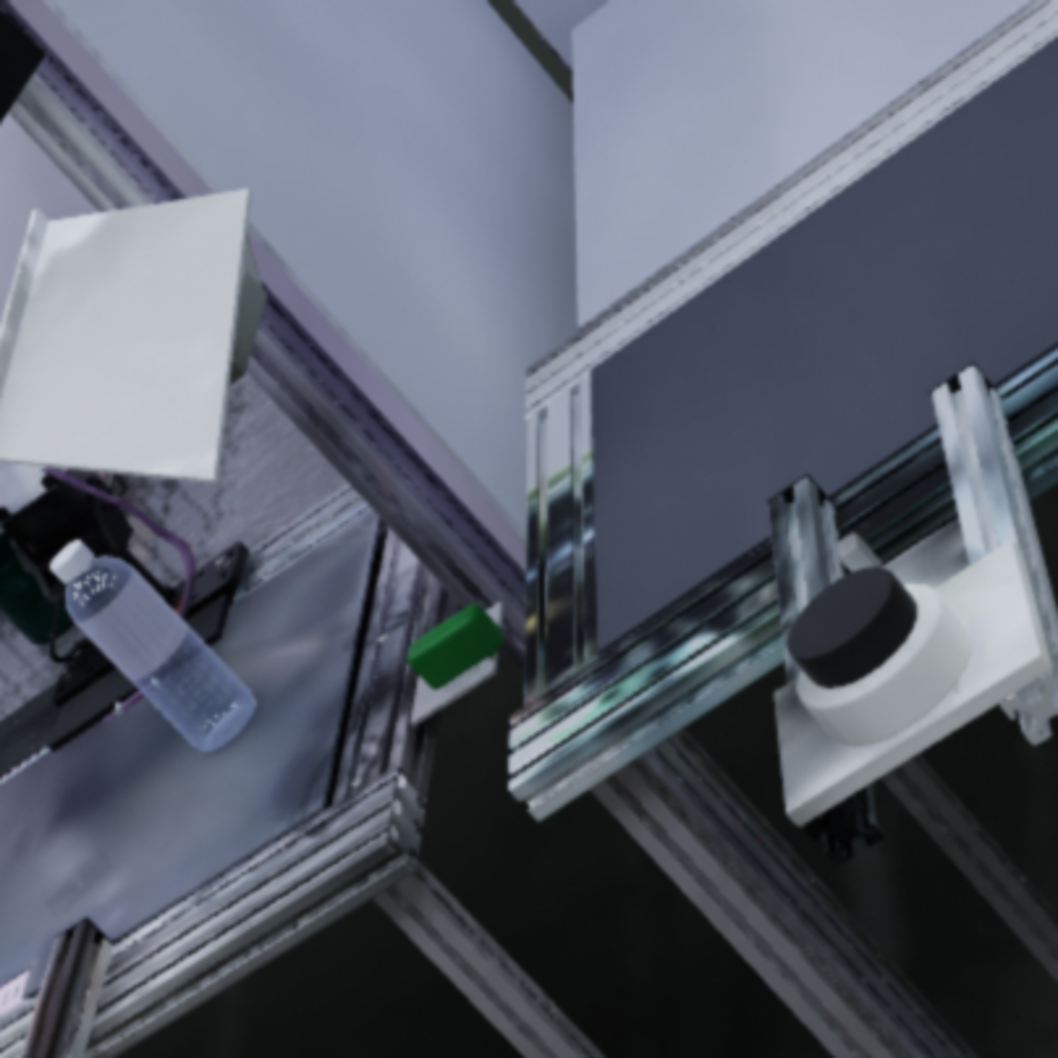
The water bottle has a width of 6 cm.
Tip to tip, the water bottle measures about 18 cm.
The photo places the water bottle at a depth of 231 cm.
